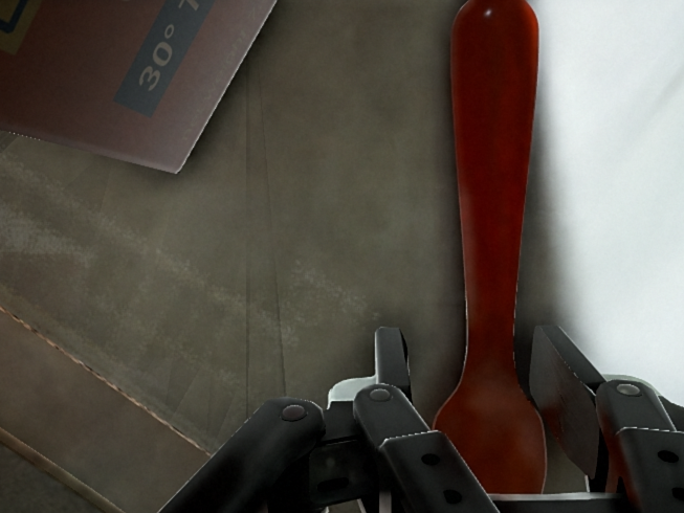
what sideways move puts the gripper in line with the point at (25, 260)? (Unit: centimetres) Left 13.3 cm
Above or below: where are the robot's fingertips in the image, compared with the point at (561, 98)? Below
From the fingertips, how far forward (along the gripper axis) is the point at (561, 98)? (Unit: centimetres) 1.8 cm
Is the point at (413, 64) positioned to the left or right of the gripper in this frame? Left
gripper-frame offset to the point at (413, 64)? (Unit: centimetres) Left 1.6 cm, up 7.9 cm and forward 2.2 cm
